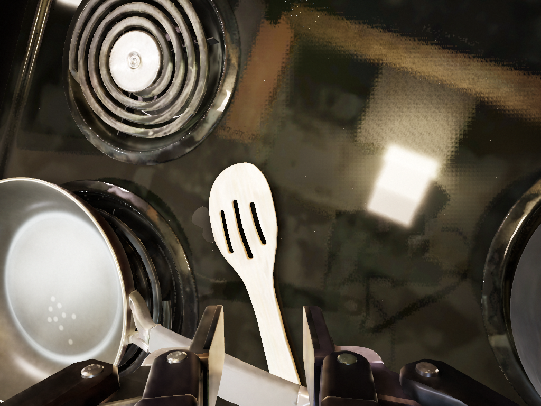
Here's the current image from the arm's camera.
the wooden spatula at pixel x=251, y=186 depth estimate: 0.324 metres
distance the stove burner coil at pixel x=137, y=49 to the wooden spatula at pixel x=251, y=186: 0.161 metres
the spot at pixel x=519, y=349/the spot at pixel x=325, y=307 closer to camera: the spot at pixel x=519, y=349
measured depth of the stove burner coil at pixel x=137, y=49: 0.343 metres
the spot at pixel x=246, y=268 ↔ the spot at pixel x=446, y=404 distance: 0.252 metres
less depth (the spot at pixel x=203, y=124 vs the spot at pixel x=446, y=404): the spot at pixel x=446, y=404
